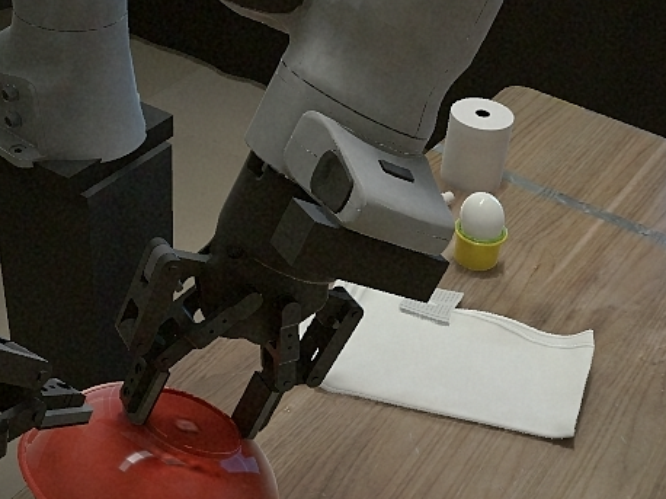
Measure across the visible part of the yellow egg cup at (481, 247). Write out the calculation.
Real size ≈ 4.6 cm
Edge pixels: (455, 241), (500, 252)
Apparent size = sqrt((500 - 455)^2 + (252 - 241)^2) = 46 px
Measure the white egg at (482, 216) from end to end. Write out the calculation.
Real size ≈ 4.6 cm
Edge pixels: (482, 192), (482, 239)
Apparent size = 239 - 192 = 47 px
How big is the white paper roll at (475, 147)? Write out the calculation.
Real size ≈ 10.5 cm
Edge pixels: (467, 192), (485, 98)
Apparent size = sqrt((485 - 467)^2 + (192 - 98)^2) = 96 px
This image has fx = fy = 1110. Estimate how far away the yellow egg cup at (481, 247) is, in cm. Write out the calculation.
Distance = focal length * real size / apparent size = 1110 * 4.6 / 46 = 111.0 cm
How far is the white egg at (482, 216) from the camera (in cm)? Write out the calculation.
Distance = focal length * real size / apparent size = 1110 * 4.6 / 47 = 108.6 cm
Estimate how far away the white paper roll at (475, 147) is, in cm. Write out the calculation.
Distance = focal length * real size / apparent size = 1110 * 10.5 / 96 = 121.4 cm
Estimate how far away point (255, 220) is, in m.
0.575
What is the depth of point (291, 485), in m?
0.872
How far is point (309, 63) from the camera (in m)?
0.549
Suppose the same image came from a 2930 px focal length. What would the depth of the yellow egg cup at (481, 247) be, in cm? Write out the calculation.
Distance = focal length * real size / apparent size = 2930 * 4.6 / 46 = 293.0 cm
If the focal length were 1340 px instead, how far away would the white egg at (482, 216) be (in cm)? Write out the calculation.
Distance = focal length * real size / apparent size = 1340 * 4.6 / 47 = 131.1 cm
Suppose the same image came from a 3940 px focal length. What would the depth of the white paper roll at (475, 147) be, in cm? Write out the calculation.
Distance = focal length * real size / apparent size = 3940 * 10.5 / 96 = 430.9 cm
